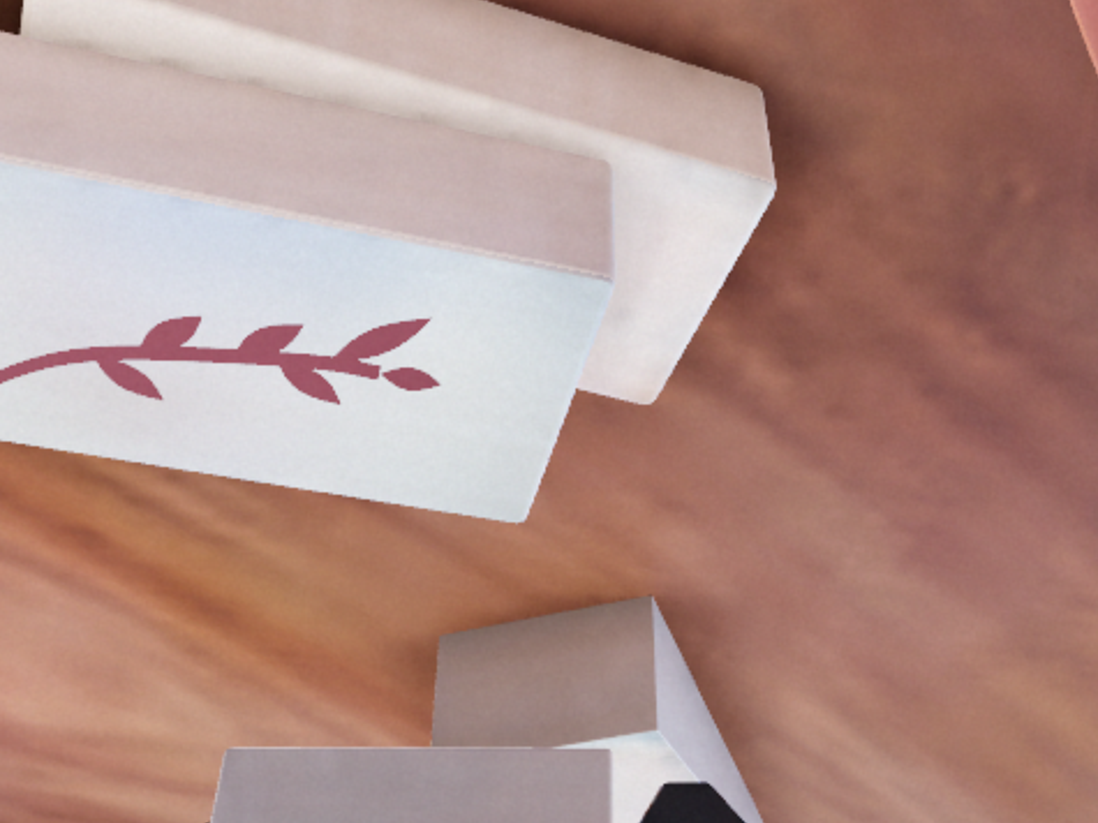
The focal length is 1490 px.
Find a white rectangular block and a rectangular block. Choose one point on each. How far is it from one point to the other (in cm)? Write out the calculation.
White rectangular block: at (257, 260), depth ≈ 10.9 cm
Rectangular block: at (493, 72), depth ≈ 12.0 cm
Gap across the image ≈ 2.3 cm
Depth gap = 12.0 − 10.9 = 1.1 cm
Straight-line distance = √(gap across the image² + depth gap²) = √(2.3² + 1.1²) = 2.5 cm
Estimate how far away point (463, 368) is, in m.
0.12
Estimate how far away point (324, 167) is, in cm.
11.1
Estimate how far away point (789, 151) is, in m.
0.14
